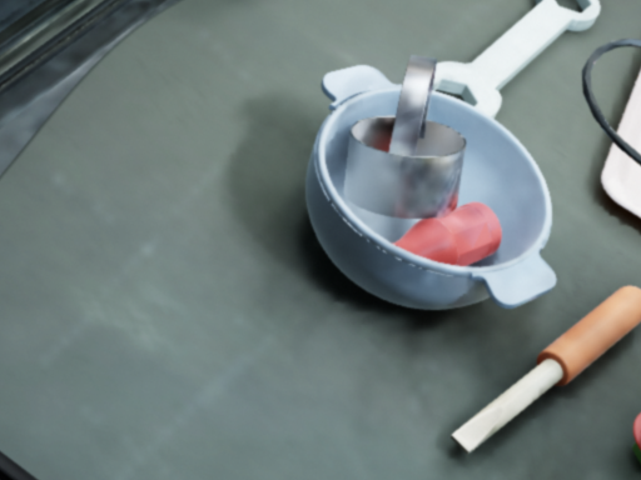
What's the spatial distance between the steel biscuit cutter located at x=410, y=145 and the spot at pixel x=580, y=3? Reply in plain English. Roughly 273 mm in a straight line.
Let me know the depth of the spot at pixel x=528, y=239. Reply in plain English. Around 885 mm.
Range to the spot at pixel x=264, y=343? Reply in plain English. About 843 mm from the camera.
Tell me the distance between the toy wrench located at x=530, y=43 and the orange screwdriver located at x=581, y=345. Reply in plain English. I'd say 227 mm.
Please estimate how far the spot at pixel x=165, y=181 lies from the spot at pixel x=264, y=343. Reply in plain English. My estimate is 103 mm.
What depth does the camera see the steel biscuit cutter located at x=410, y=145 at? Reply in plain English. The camera is 858 mm from the steel biscuit cutter located at x=410, y=145.
